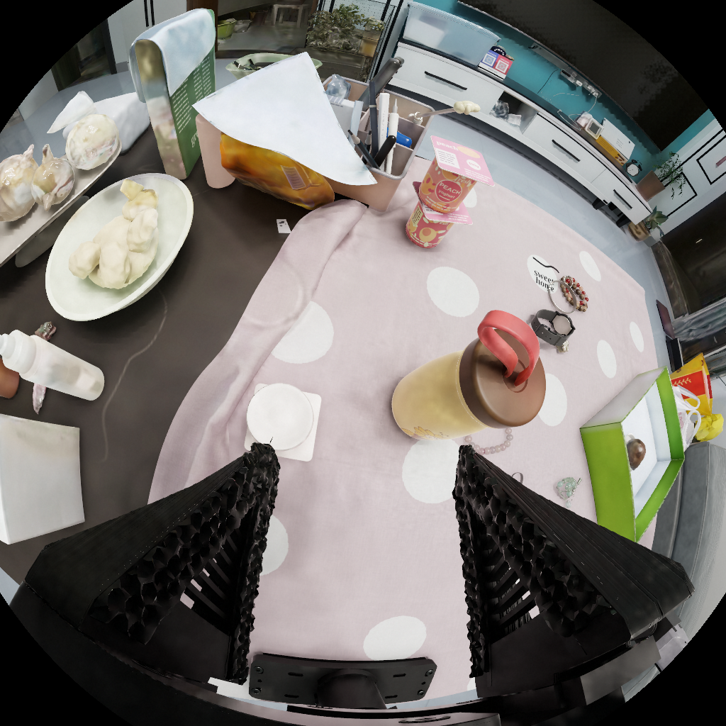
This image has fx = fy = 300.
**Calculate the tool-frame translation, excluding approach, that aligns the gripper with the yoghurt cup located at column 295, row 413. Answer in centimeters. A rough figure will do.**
left: 5 centimeters, then down: 5 centimeters

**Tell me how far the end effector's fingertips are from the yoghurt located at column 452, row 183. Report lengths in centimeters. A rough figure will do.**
approx. 27 centimeters

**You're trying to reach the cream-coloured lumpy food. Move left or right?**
left

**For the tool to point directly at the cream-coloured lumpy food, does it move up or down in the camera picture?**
up

